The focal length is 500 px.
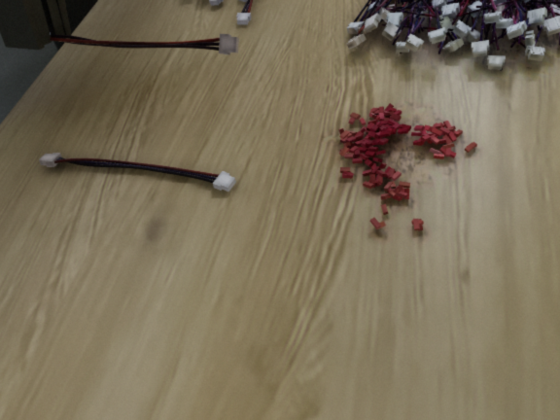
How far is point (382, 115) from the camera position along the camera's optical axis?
0.301m

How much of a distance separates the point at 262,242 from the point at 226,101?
4.53 inches

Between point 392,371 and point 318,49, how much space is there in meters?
0.230

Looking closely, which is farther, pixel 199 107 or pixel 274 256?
pixel 199 107

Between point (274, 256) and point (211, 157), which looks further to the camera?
point (211, 157)

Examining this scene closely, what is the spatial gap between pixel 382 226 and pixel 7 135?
24.9 centimetres

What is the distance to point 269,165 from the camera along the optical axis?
0.291 metres

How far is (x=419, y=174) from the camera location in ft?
0.901

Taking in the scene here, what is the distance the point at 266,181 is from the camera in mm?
284

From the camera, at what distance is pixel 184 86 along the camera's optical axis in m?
0.344

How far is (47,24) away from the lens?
11.18 inches

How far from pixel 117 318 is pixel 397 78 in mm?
222

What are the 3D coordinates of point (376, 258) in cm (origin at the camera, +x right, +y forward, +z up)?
(4.7, 24.6, -2.4)

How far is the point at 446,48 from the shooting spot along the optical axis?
32.9 centimetres

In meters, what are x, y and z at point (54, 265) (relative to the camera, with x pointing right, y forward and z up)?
(-0.117, 0.265, -0.029)

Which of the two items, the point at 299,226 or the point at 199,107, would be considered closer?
the point at 299,226

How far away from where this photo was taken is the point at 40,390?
22.4 centimetres

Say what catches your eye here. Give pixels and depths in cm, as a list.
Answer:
- wire assembly (226, 48): 26.4 cm
